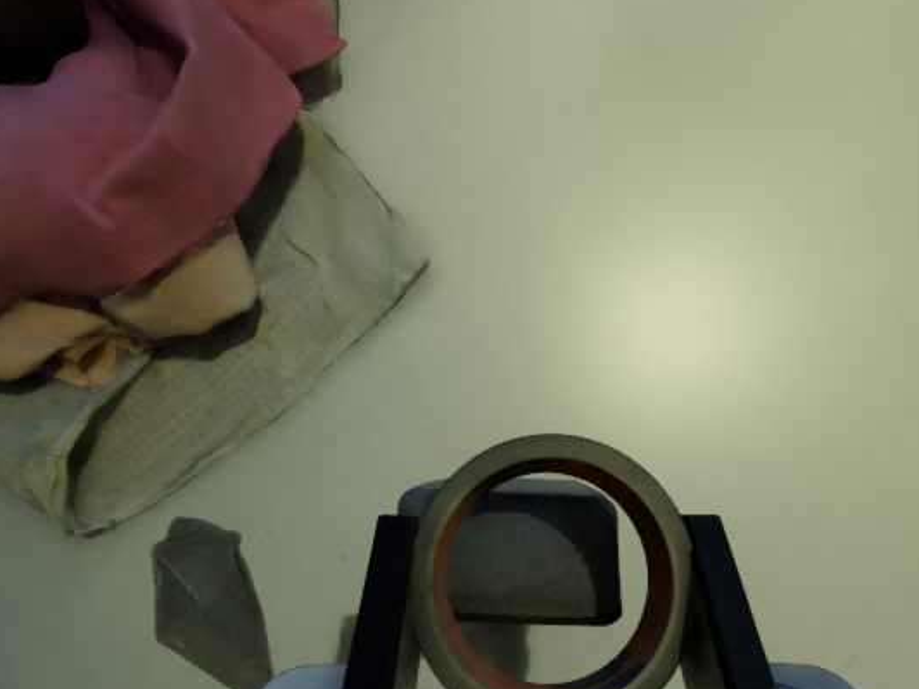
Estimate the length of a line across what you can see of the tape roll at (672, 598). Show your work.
Actual size: about 4.4 cm
Edges: (412, 571), (690, 571)
Size in pixels = 690 - 412 = 278 px
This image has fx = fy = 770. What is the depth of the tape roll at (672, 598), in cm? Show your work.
Depth = focal length * actual size / size in pixels = 770 * 4.4 / 278 = 12.2 cm
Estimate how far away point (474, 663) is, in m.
0.130
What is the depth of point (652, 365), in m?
0.297
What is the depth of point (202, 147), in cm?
24.2
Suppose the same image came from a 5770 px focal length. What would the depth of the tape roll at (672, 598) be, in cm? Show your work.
Depth = focal length * actual size / size in pixels = 5770 * 4.4 / 278 = 91.3 cm
